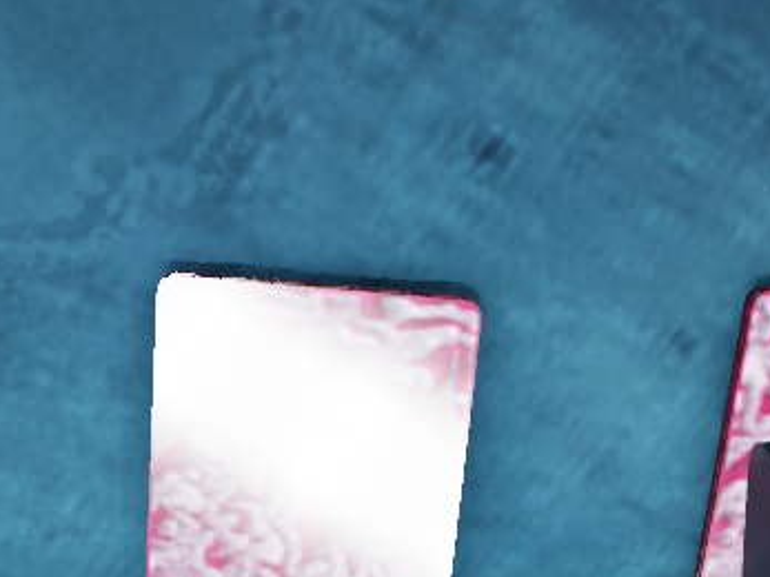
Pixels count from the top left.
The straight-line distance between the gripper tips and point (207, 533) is 11 centimetres.
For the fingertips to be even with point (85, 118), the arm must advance 10 centimetres.
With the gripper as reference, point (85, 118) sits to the left.
